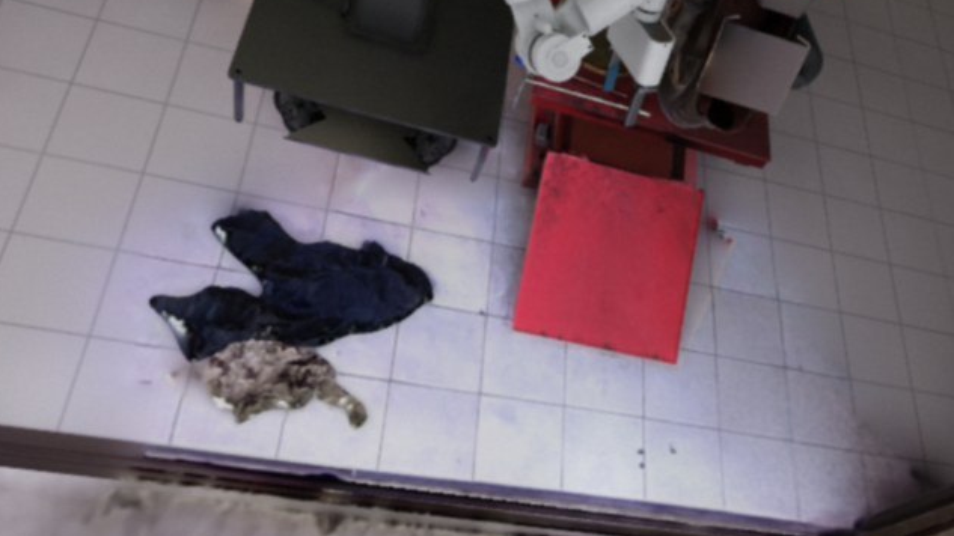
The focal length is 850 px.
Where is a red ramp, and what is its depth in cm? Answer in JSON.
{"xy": [570, 291], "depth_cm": 205.5}
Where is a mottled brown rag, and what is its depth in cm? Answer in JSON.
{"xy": [231, 387], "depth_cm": 173.0}
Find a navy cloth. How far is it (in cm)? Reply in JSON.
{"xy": [305, 301], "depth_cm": 185.7}
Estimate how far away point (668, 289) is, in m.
2.127
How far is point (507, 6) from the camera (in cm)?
208.1
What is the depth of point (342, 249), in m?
1.923
